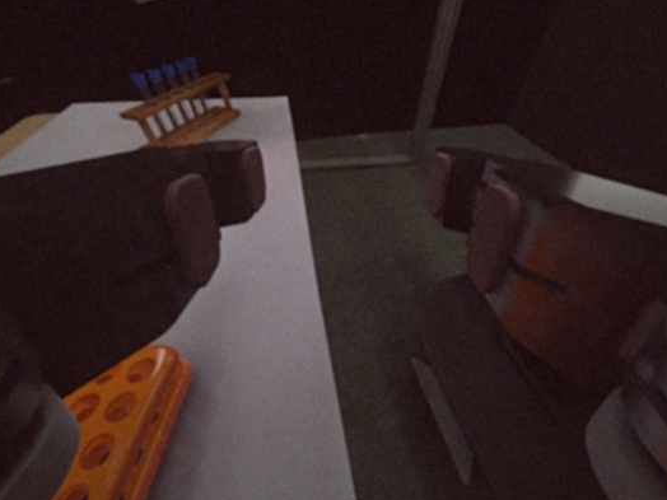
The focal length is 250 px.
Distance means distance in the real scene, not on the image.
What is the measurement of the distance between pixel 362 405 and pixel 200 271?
0.785m

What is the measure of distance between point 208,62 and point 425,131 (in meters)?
1.213

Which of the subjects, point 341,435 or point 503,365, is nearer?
point 341,435

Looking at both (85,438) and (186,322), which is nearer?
(85,438)

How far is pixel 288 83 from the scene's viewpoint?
1478 millimetres

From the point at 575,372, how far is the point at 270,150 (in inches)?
20.39

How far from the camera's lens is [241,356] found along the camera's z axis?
24.1cm

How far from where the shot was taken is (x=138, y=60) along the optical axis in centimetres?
130.1

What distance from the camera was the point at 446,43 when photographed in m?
1.081

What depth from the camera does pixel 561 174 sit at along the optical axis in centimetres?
6.6

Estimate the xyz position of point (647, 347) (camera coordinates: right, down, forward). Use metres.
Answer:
(0.047, 0.015, 0.034)

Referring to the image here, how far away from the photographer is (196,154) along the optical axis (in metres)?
0.090

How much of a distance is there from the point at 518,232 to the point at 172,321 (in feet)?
0.285

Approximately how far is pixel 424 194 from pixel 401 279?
1.976ft

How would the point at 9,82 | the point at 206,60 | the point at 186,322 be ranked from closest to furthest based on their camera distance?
the point at 186,322, the point at 9,82, the point at 206,60

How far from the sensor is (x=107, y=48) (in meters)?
1.273

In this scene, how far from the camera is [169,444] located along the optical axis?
0.667 feet

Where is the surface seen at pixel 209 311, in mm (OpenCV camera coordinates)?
(-124, 61, 272)

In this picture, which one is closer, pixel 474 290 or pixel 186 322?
pixel 186 322

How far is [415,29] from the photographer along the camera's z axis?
1.379 metres

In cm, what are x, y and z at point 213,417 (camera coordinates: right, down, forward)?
(-9.2, 13.0, 21.2)

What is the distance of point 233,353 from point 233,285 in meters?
0.075

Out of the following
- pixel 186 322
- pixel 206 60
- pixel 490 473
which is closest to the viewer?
pixel 186 322
